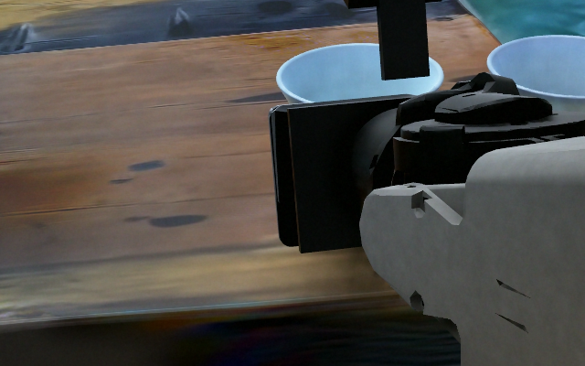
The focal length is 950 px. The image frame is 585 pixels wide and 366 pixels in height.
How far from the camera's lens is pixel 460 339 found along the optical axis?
270 mm

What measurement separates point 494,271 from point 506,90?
10.3cm

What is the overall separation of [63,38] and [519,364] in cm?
64.2

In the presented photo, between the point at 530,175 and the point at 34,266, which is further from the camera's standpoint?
the point at 34,266

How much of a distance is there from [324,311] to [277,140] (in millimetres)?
93

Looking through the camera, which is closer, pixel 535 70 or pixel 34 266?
pixel 34 266

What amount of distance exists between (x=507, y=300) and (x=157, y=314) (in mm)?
257

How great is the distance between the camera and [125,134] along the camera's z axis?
639 mm

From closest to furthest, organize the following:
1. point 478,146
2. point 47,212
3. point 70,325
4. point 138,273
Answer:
point 478,146, point 70,325, point 138,273, point 47,212

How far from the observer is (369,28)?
788 mm

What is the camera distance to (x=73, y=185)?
57.9cm

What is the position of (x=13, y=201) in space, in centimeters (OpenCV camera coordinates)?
(-16.5, 1.1, 56.4)

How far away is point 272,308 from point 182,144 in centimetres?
18.7

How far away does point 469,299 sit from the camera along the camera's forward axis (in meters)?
0.254

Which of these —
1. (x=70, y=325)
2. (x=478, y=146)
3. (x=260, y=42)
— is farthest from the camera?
(x=260, y=42)

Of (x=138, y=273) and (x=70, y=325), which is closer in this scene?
(x=70, y=325)

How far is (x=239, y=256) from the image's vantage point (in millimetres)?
504

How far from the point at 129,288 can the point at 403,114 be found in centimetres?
19.2

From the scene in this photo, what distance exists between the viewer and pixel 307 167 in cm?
42.3

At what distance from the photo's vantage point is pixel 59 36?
81.0 centimetres

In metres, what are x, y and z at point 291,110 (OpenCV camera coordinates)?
(-0.001, -0.032, 0.418)

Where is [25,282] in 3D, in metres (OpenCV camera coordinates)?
(-0.138, 0.051, 0.490)

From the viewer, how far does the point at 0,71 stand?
0.739 metres
